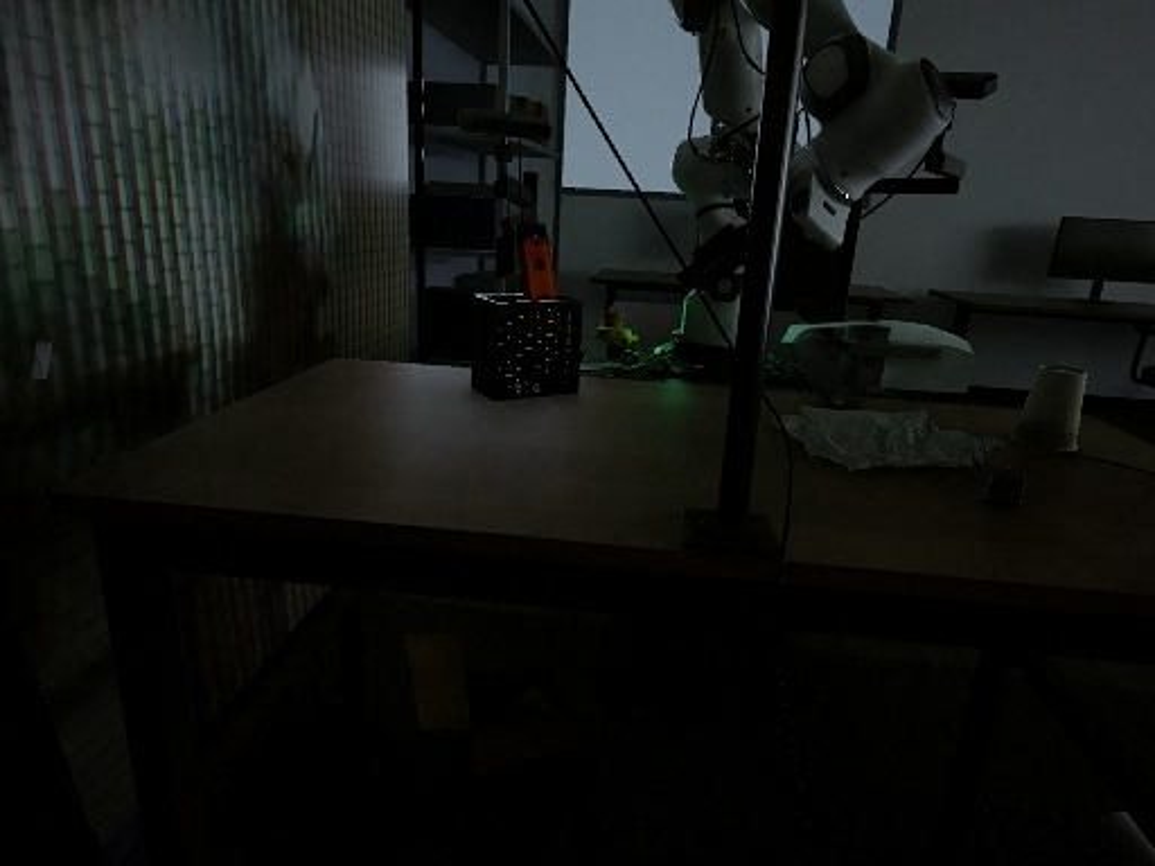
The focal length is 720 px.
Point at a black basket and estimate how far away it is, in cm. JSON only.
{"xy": [486, 384], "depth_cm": 100.9}
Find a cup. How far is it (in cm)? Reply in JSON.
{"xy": [1050, 411], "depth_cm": 90.4}
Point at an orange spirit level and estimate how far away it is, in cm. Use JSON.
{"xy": [526, 237], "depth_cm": 103.8}
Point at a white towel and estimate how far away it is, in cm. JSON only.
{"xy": [822, 429], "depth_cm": 91.4}
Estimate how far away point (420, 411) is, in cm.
93.1
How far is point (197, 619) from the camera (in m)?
1.266
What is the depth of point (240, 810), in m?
1.372
